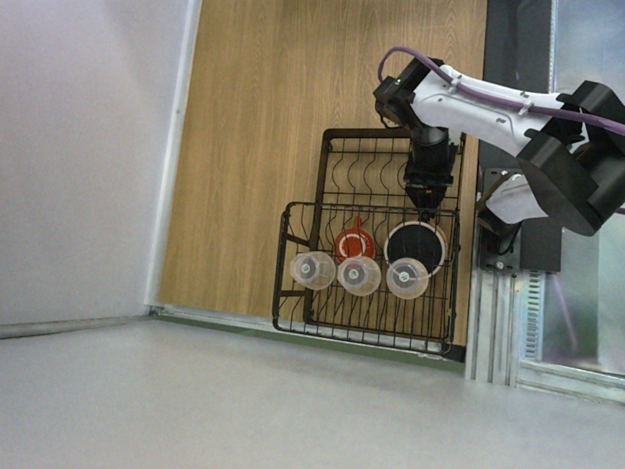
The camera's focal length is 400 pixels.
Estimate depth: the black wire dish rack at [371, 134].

Somewhere near 83.9 cm.

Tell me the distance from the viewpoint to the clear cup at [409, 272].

I'd estimate 56.6 cm.

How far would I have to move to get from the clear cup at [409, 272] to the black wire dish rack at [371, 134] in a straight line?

38.0 cm or so.

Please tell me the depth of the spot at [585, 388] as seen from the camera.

The camera is 71.8 cm from the spot at [585, 388].

